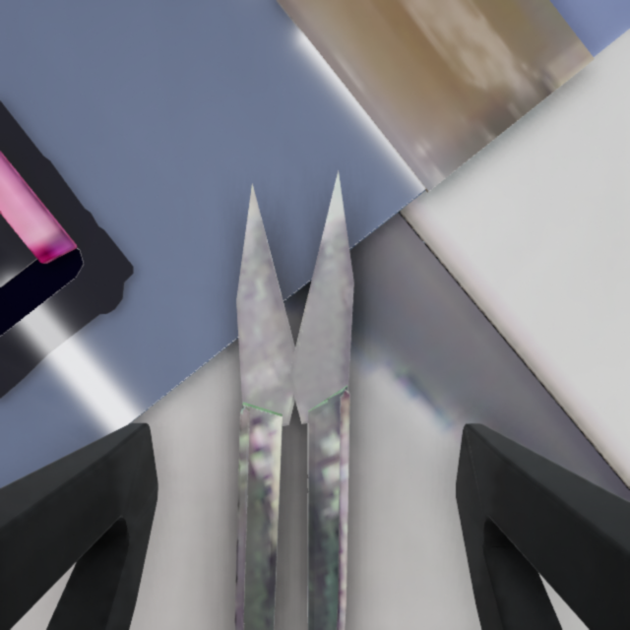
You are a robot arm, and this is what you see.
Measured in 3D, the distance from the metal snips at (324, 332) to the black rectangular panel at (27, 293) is 54 millimetres.
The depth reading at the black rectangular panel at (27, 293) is 101 millimetres.
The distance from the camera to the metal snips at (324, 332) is 97 millimetres.
